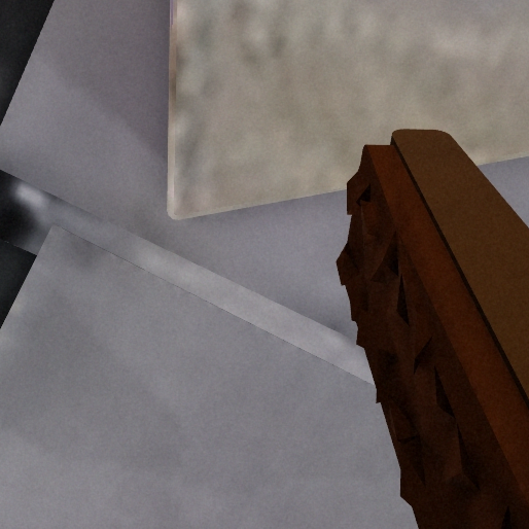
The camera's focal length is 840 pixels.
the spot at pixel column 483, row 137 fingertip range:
5 centimetres
